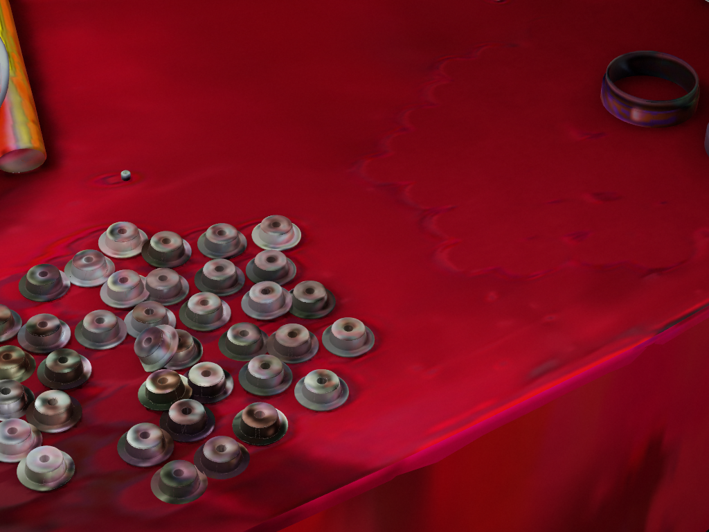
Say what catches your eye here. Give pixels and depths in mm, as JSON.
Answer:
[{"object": "flanged metal bushing", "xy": [51, 284], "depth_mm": 1174}, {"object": "loose metal collar", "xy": [642, 110], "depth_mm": 1336}]

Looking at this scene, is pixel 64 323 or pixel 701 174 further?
pixel 701 174

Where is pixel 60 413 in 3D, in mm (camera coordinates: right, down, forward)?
(-177, 89, 1082)

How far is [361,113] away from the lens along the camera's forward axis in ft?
4.424

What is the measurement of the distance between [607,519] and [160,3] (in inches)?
21.69

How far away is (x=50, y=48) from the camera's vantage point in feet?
4.613

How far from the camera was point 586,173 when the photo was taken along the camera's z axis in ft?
4.259

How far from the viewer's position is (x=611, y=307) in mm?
1185

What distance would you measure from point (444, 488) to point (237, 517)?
14.7 cm

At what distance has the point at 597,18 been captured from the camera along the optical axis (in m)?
1.461

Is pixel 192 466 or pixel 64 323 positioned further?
pixel 64 323

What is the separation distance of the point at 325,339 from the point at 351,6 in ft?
1.334

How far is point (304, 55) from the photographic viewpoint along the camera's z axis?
1408mm

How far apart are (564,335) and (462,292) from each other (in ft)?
0.249

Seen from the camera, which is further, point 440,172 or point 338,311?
point 440,172

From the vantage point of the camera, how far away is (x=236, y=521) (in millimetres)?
1033

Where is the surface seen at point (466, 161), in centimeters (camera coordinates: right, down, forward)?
(8.1, -7.6, 130.6)

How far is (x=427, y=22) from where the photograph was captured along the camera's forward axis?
4.756 ft
